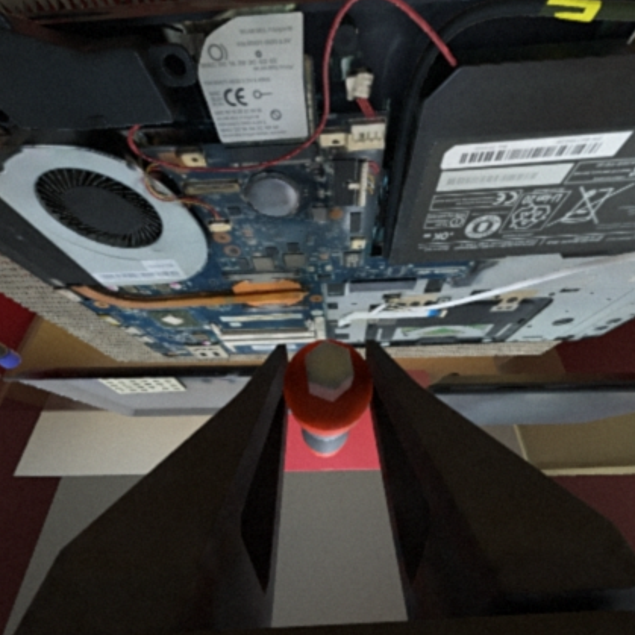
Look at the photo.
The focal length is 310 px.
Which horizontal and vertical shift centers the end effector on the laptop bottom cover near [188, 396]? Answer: Left: 18.9 cm, down: 29.0 cm.
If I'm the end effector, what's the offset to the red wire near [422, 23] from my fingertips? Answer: Right: 2.2 cm, up: 9.6 cm, forward: 0.7 cm.
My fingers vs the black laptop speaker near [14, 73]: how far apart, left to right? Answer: Left: 8.0 cm.
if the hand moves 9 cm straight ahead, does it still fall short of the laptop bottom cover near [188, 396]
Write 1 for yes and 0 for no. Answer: 1
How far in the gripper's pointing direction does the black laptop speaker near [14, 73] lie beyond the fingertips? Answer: 1.3 cm.
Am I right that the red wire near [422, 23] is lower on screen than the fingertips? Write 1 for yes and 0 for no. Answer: 0.
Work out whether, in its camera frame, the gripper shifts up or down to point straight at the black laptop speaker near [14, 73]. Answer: Up.
